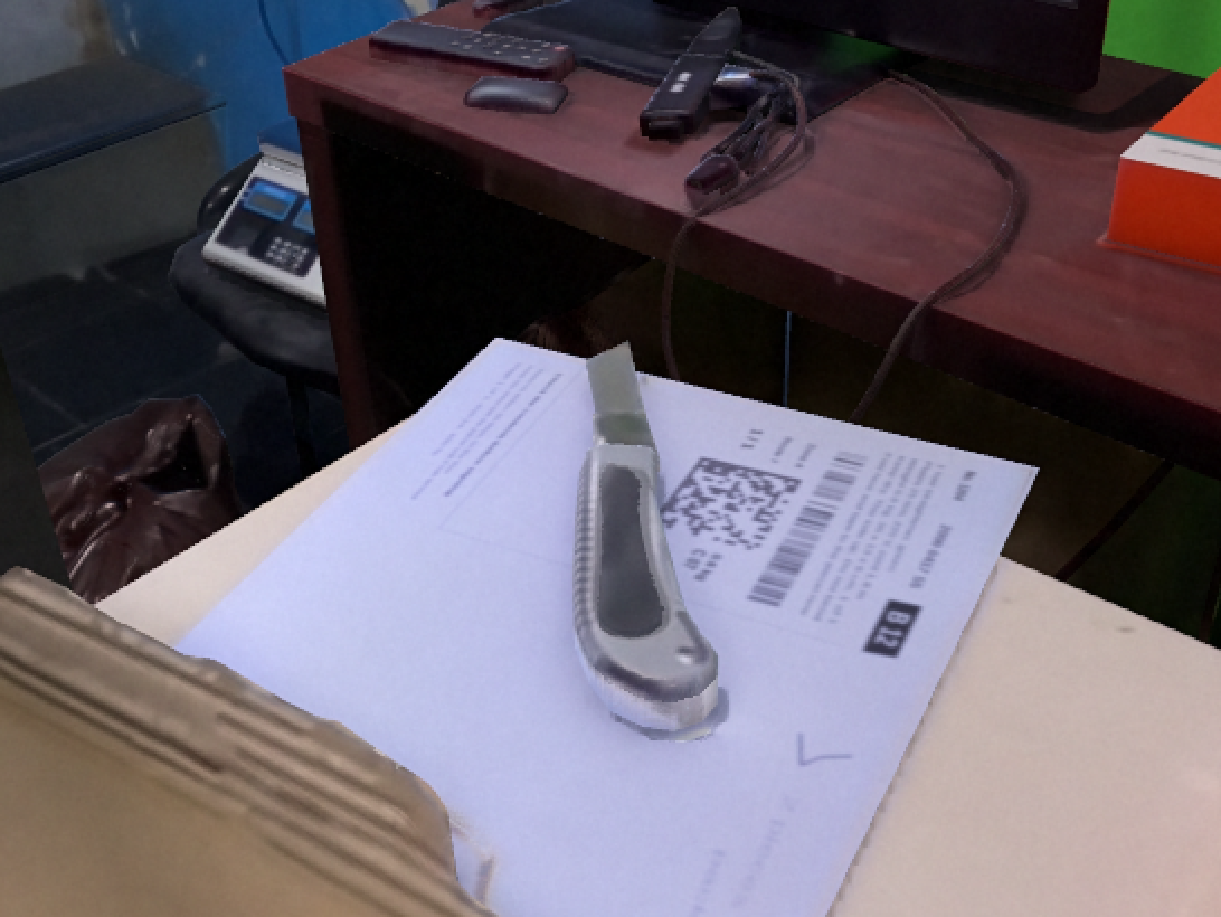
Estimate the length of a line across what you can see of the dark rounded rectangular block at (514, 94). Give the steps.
True size ≈ 5.7 cm
Edges: (467, 90), (565, 99)
Apparent size = √((565 - 467)² + (99 - 90)²) = 98 px
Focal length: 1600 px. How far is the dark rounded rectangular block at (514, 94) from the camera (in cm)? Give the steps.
Depth = focal length · true size / apparent size = 1600 · 5.7 / 98 = 93.1 cm
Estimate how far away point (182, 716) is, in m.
0.440
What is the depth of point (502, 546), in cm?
52.0
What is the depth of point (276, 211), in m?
1.505
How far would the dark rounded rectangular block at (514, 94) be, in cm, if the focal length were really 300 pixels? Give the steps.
Depth = focal length · true size / apparent size = 300 · 5.7 / 98 = 17.4 cm
